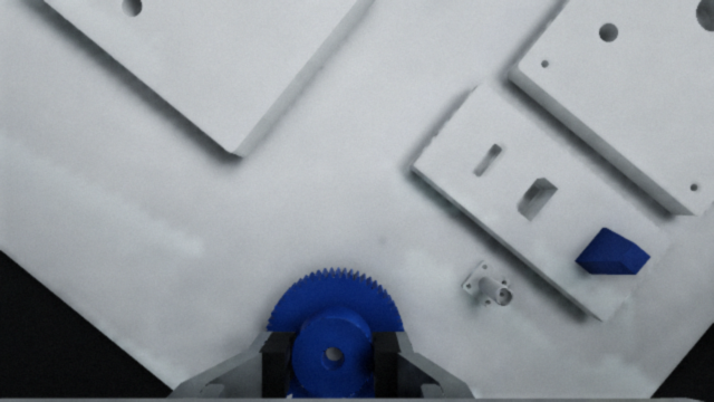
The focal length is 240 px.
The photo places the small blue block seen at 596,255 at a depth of 106 mm.
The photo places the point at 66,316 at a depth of 128 mm.
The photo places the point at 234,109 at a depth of 107 mm.
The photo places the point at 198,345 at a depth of 121 mm.
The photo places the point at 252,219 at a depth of 121 mm.
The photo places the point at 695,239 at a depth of 121 mm.
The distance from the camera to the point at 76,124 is 120 mm.
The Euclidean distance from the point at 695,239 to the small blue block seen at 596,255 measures 66 mm.
